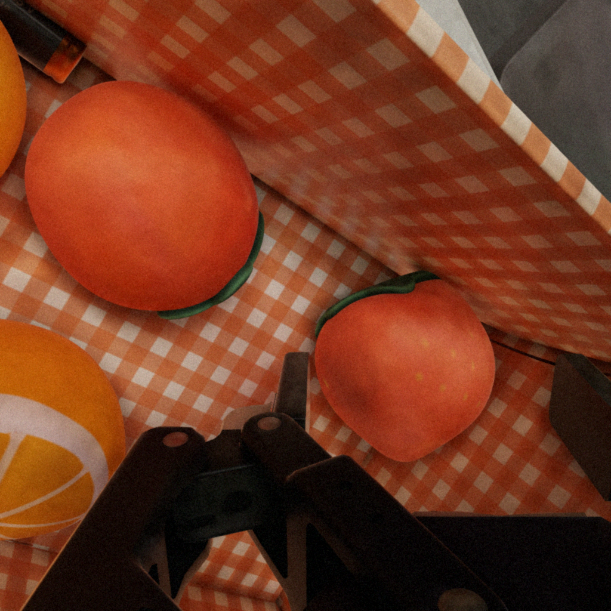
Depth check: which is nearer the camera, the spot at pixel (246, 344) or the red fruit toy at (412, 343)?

The red fruit toy at (412, 343).

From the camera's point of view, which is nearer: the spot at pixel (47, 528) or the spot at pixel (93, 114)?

The spot at pixel (93, 114).

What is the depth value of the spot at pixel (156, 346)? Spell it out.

One hundred seventy millimetres.

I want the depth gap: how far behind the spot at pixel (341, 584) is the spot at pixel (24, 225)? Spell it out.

Sixty-two millimetres.

